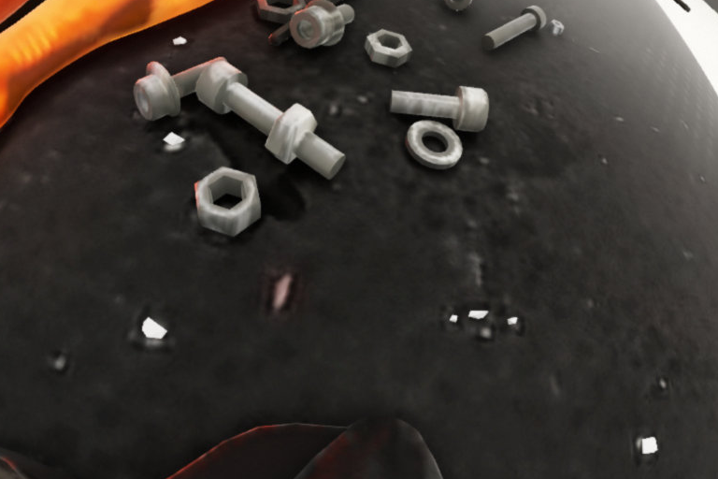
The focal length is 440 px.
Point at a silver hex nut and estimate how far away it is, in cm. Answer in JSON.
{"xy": [224, 221], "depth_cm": 6.9}
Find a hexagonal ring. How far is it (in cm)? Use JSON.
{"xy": [282, 13], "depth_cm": 10.8}
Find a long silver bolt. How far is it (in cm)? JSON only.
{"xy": [296, 128], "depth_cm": 7.6}
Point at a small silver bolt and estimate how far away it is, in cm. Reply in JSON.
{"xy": [157, 90], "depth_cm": 7.9}
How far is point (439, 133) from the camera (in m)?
0.092
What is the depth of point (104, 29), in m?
0.093
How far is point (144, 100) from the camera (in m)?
0.084
